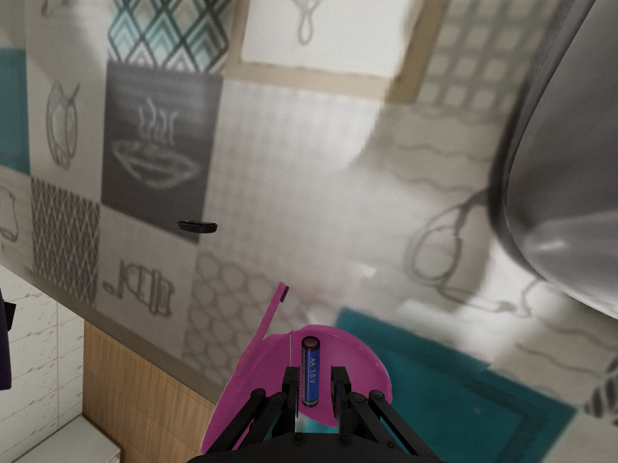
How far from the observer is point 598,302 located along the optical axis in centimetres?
8.4

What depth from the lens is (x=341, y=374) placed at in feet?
0.375

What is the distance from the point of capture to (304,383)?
14.1cm

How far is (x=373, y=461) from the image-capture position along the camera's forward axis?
6.5 cm

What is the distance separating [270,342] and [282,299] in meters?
0.026

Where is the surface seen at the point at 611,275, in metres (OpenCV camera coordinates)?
(0.106, 0.016, 0.070)

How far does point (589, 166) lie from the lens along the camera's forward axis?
66 mm

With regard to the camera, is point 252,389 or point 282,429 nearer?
point 282,429

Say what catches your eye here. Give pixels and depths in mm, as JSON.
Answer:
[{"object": "black battery cover", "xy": [208, 228], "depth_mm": 153}]

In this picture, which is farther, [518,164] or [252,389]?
[252,389]

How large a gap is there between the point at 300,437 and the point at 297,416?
0.136ft

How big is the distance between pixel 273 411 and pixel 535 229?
140 mm

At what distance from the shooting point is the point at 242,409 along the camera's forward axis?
89mm

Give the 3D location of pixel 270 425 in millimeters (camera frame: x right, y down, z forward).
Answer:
(-16, 79, 81)

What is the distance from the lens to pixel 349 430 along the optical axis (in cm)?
9.3

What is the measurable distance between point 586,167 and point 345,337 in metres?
0.132

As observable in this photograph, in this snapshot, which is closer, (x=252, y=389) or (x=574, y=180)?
(x=574, y=180)

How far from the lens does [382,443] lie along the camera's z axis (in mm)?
74
